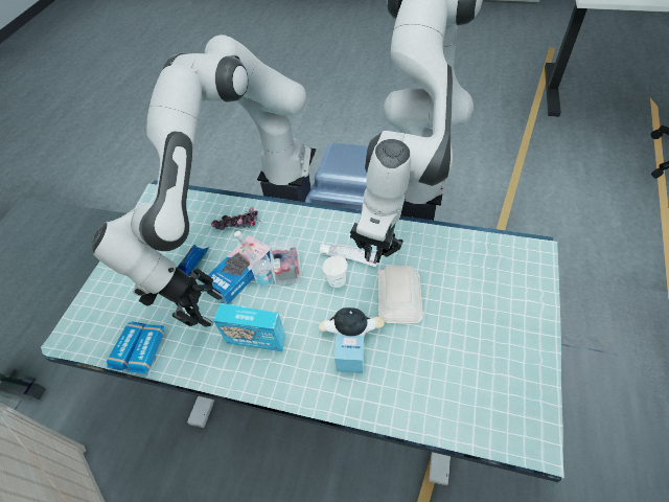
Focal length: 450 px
* **the blue cookie box located at [246, 333] camera depth:** 120 cm
* **the light blue box located at [343, 358] camera depth:** 114 cm
* **the clear plastic box located at [282, 261] camera depth:** 134 cm
* **the biscuit packet located at [154, 338] camera depth:** 127 cm
